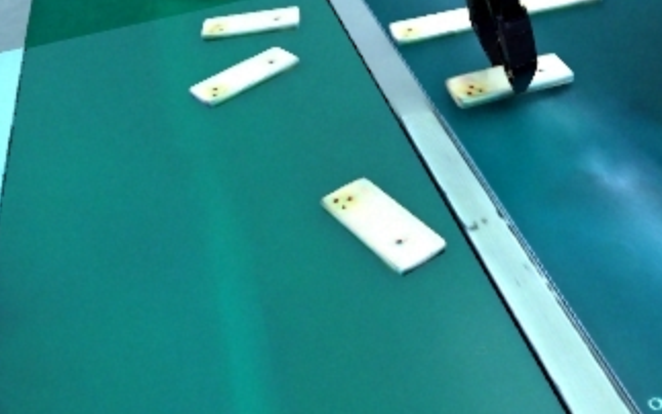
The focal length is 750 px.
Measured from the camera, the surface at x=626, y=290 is 20.9 inches away.
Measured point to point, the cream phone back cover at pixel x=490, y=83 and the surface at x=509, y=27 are 3.6 inches apart.
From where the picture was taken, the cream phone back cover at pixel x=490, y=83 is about 29.4 inches away.
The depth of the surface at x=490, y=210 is 24.6 inches.
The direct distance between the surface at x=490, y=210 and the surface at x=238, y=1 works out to 22.1 inches.
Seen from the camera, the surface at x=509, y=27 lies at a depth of 26.1 inches.
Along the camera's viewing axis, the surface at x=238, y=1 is 41.0 inches out.
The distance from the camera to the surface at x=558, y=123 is 27.8 inches.
